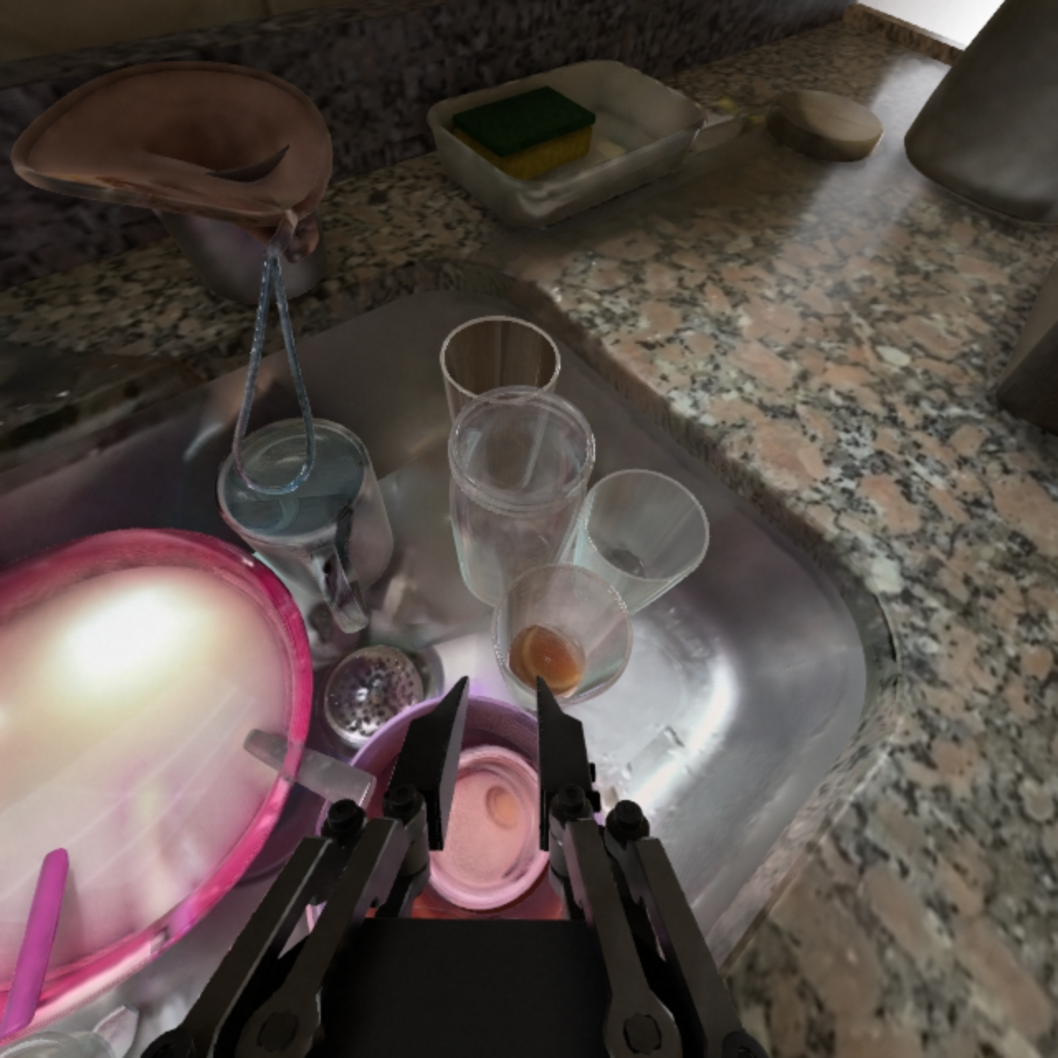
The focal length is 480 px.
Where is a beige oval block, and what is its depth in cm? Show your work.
Location: (824, 124)
Opposite edges: (770, 108), (877, 143)
Size in the image = sqrt((877 - 770)^2 + (143 - 108)^2) = 113 px
Actual size ≈ 8.6 cm
Distance from the camera = focal length * actual size / size in the image = 480 * 8.6 / 113 = 36.5 cm
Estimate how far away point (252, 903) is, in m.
0.237
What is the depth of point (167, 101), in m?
0.209
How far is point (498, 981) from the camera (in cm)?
7.9
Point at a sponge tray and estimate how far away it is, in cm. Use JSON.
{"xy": [655, 114], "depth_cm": 35.2}
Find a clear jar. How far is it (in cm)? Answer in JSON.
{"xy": [536, 458], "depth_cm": 27.4}
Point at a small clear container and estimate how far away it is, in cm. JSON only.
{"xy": [589, 650], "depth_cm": 27.9}
